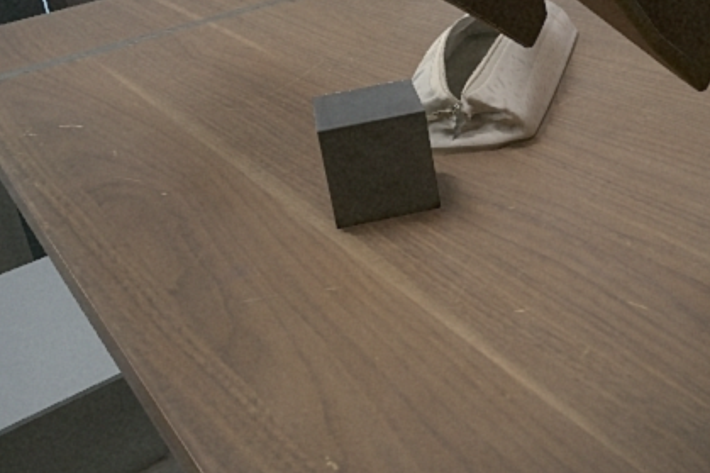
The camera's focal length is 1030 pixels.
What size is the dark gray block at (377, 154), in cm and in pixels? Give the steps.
Physical size ~ 7.1 cm
Opposite edges: (364, 87), (390, 218)
Size in the image = sqrt((390 - 364)**2 + (218 - 87)**2) = 134 px
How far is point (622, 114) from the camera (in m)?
0.59
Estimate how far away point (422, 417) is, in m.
0.36
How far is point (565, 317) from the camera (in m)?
0.41
